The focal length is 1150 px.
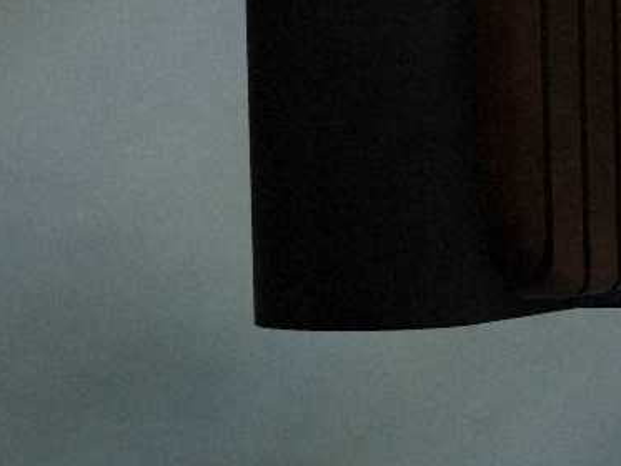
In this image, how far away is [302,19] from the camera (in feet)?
0.17

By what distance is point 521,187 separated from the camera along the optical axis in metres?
0.05

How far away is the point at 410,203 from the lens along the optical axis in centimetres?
5.0

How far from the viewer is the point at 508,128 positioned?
5.2cm

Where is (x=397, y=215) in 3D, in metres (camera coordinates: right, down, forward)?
(0.004, -0.001, 0.050)

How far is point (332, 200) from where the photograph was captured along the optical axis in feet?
0.16

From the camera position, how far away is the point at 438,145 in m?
0.05

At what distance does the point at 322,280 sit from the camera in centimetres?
5.0

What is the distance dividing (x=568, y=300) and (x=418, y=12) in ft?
0.06

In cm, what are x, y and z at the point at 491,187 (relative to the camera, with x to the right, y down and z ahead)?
(0.8, -0.2, 5.2)

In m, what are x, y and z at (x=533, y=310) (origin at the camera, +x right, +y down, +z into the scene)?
(0.011, 0.004, 0.057)

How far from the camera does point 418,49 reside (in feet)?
0.16

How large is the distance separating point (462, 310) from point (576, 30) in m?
0.01

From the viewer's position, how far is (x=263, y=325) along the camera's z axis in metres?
0.05
